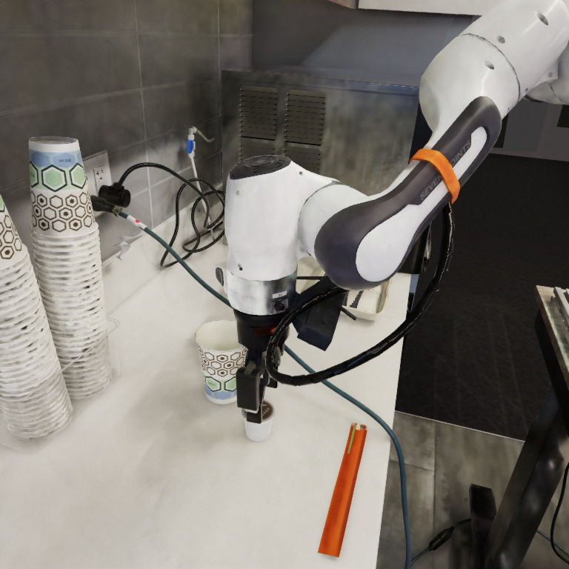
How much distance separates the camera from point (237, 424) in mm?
735
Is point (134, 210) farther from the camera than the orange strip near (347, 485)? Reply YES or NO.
YES
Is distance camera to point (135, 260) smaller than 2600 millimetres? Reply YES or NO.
YES
